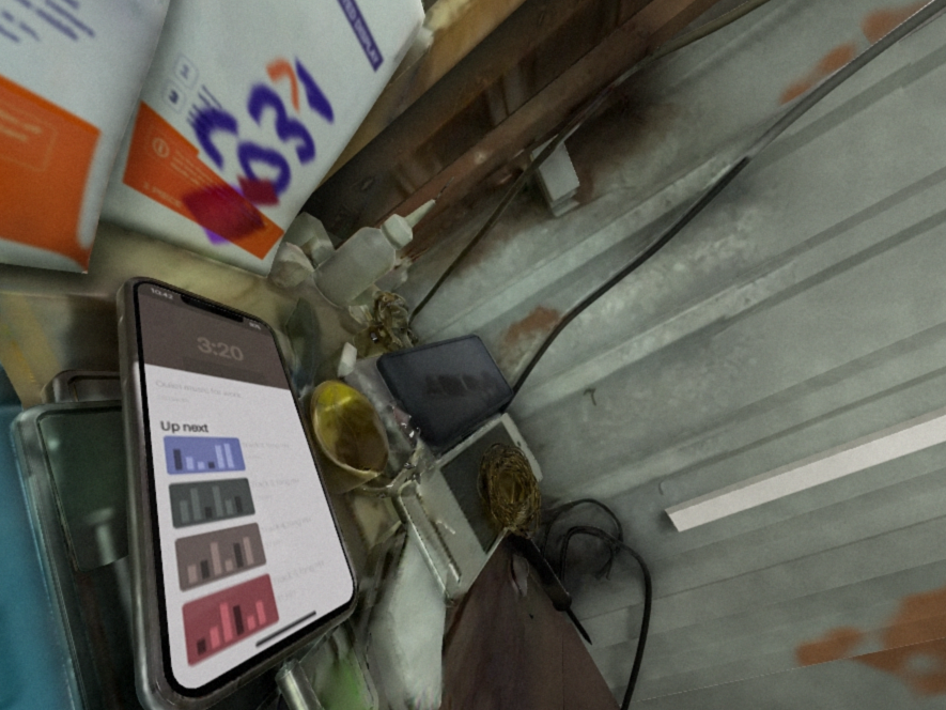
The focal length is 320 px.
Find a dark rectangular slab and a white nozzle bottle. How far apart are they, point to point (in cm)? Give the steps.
Dark rectangular slab: pixel (458, 395), depth ≈ 28.1 cm
White nozzle bottle: pixel (361, 259), depth ≈ 25.0 cm
Gap across the image ≈ 13.1 cm
Depth gap = 28.1 - 25.0 = 3.1 cm
Straight-line distance = √(gap across the image² + depth gap²) = √(13.1² + 3.1²) = 13.5 cm
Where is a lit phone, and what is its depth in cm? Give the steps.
Pixel: (206, 426)
Opposite edges: (231, 306), (249, 682)
Size in the image = √((249 - 231)² + (682 - 306)²) = 376 px
Real size ≈ 13.7 cm
Depth = focal length · real size / size in the image = 320 · 13.7 / 376 = 11.7 cm
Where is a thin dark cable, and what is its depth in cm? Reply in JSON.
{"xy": [584, 113], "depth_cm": 25.7}
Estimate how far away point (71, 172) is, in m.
0.090
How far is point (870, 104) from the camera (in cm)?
26.8
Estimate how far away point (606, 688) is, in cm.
36.4
